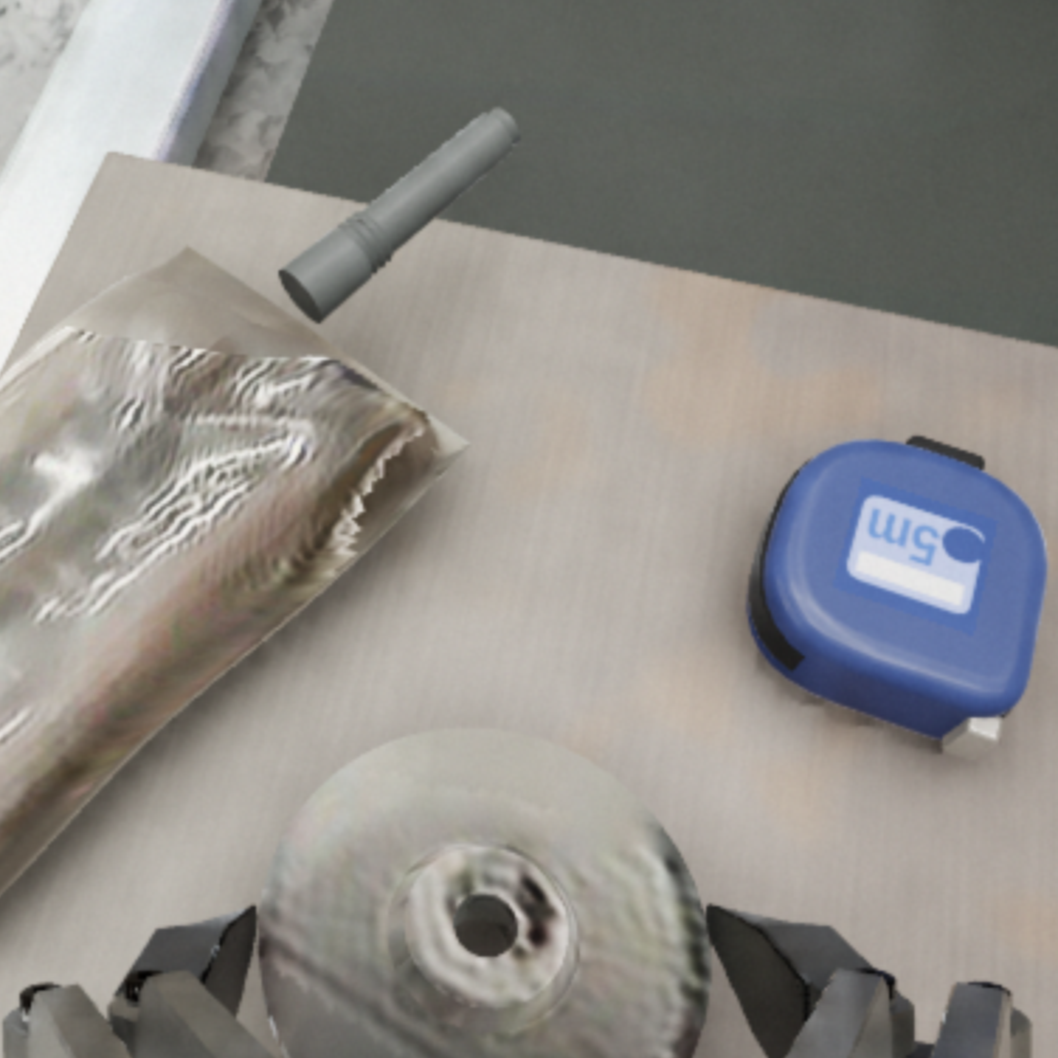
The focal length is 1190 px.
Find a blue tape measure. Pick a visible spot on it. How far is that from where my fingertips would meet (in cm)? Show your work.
Where the fingertips would meet: pixel (479, 913), depth: about 22.9 cm
Blue tape measure: pixel (935, 640), depth: about 25.3 cm
Ahead = object depth - fingertip depth = 25.3 - 22.9 = 2.4 cm
Right of the fingertips: about 9.9 cm
Down from the fingertips: about -5.0 cm
Total distance = sqrt(ahead^2 + right^2 + down^2) = sqrt(2.4^2 + 9.9^2 + (-5.0)^2) = 11.3 cm
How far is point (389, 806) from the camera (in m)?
0.23
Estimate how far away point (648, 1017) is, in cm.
21.2
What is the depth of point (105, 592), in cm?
23.2
